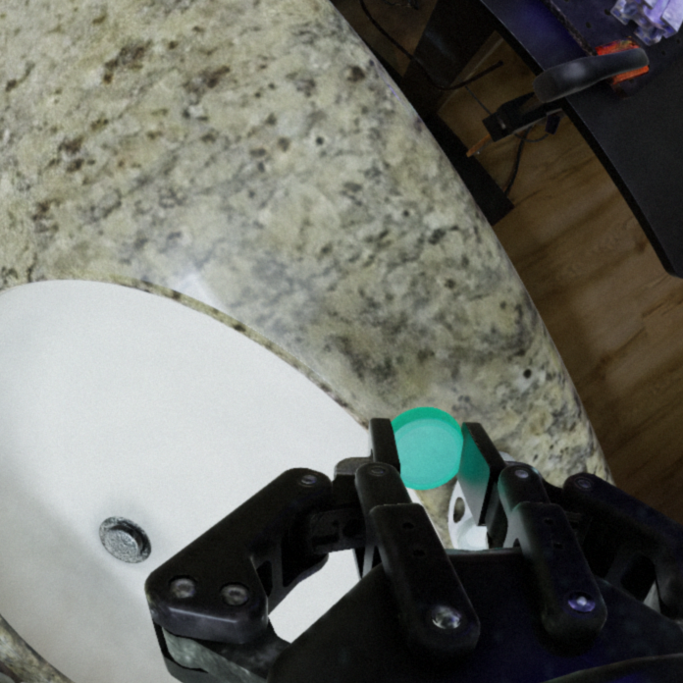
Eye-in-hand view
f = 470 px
From this vantage point, how far off is point (x=343, y=423)? [inches] 11.7 inches
Of point (x=425, y=516) and point (x=249, y=27), is the latter farther from the camera? yep
Measure how much further back point (x=658, y=303) is relative to point (x=660, y=16). [inches] 33.1 inches
From the camera, how far is point (x=86, y=223)? [inches] 7.5 inches
What is the depth value of point (x=134, y=209)? [inches] 7.5 inches
